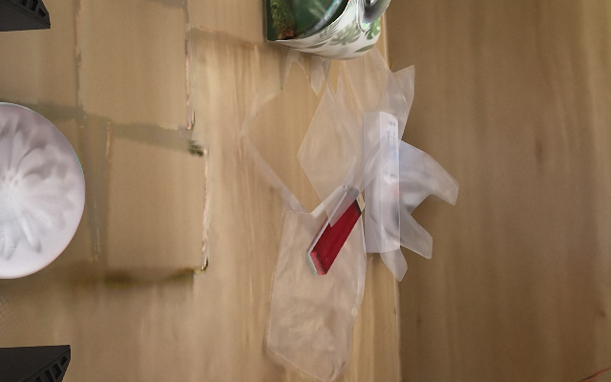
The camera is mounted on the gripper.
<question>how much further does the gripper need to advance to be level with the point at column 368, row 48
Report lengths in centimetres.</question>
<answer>Roughly 23.4cm</answer>
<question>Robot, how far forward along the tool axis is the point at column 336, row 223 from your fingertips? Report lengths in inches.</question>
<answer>Roughly 9.9in</answer>
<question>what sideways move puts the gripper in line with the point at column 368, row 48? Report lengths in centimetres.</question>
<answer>Right 12.2cm</answer>
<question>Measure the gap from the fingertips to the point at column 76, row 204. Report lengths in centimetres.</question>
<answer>Roughly 5.6cm</answer>
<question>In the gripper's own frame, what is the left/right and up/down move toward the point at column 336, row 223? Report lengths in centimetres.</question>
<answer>Right 10.1cm; down 3.3cm</answer>
